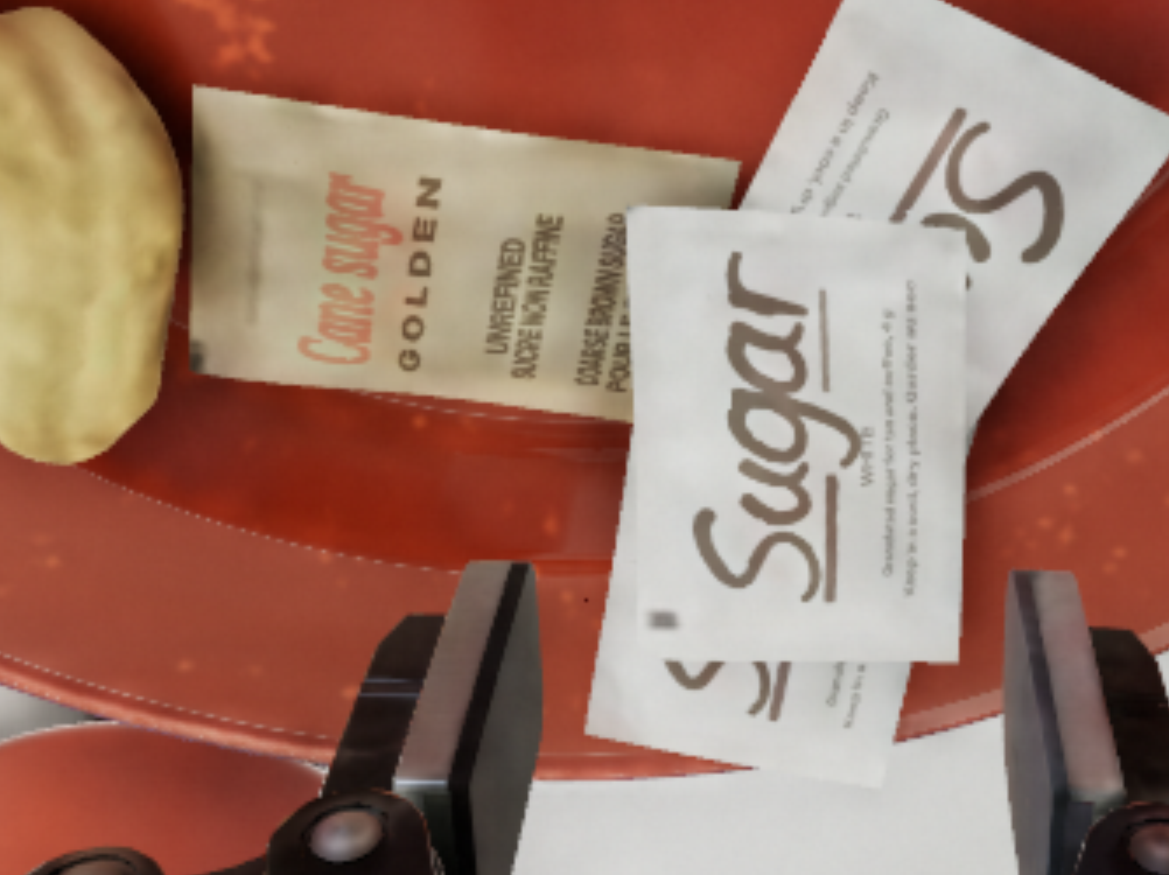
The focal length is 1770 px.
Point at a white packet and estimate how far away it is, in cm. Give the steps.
Location: (855, 502)
Edges: (633, 434), (966, 434)
Apparent size = 966 - 633 = 333 px
Actual size ~ 4.0 cm
Depth = focal length * actual size / apparent size = 1770 * 4.0 / 333 = 21.3 cm
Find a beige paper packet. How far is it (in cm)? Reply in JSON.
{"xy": [533, 285], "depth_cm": 21.1}
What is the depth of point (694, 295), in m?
0.206
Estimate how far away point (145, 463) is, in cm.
21.4
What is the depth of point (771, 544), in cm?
21.9
